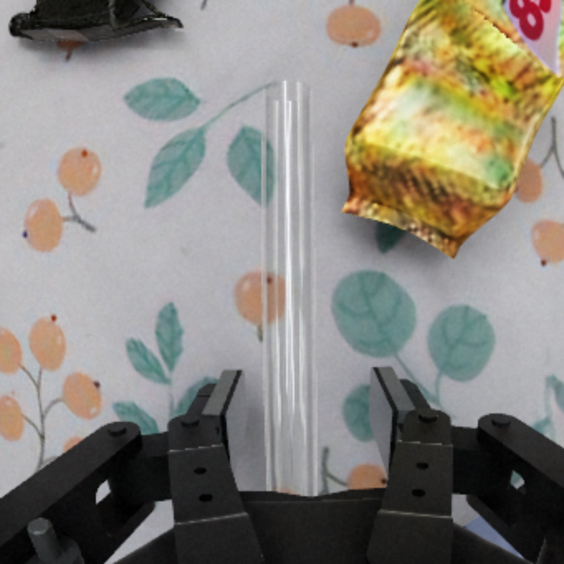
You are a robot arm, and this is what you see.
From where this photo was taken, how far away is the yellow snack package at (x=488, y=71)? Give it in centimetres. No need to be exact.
13 cm
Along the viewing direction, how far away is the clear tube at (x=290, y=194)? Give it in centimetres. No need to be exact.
16 cm
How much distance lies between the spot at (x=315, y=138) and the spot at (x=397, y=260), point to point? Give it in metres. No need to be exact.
0.06 m
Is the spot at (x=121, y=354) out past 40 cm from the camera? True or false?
false
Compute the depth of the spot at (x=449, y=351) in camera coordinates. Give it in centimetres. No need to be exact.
17 cm
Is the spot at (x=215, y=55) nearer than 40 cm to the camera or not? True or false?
true
